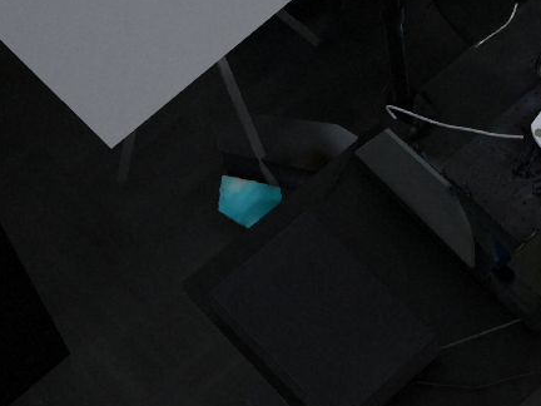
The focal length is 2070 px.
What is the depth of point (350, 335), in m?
3.683
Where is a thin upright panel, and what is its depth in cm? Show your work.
Pixel: (411, 176)
Edges: (369, 141), (501, 268)
Apparent size = sqrt((501 - 369)^2 + (268 - 141)^2) = 183 px
Physical size: about 32.7 cm
Depth = focal length * physical size / apparent size = 2070 * 32.7 / 183 = 369.9 cm
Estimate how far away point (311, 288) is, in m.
3.728
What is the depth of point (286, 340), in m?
3.683
